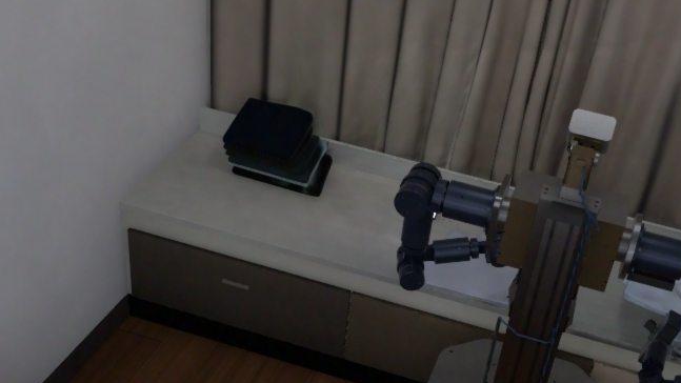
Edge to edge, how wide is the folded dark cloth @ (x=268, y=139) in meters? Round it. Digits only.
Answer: 0.3
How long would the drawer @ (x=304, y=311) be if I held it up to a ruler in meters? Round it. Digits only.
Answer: 0.8
